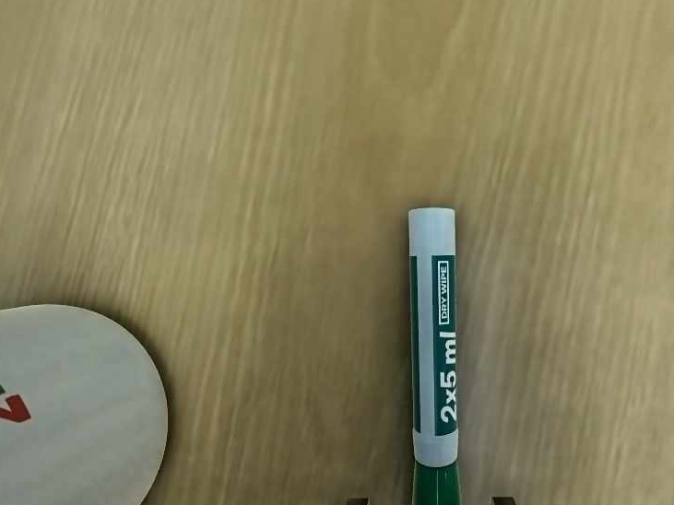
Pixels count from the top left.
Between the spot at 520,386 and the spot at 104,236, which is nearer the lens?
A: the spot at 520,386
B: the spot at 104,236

A

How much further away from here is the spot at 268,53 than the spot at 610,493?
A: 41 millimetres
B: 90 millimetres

A

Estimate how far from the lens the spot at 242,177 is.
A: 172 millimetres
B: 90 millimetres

A

